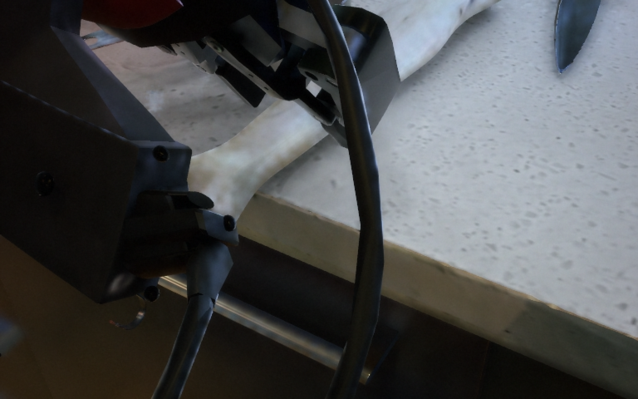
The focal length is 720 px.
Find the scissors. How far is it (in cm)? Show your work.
Location: (576, 12)
Edge pixels: (553, 32), (586, 39)
Span in the image = sqrt((586 - 553)**2 + (39 - 32)**2) = 34 px
True span ~ 2.0 cm
Depth = focal length * true span / span in the image = 720 * 2.0 / 34 = 42.4 cm
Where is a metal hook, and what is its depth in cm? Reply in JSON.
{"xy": [144, 304], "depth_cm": 45.8}
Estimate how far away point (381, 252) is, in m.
0.154
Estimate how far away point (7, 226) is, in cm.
17.2
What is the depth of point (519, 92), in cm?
39.6
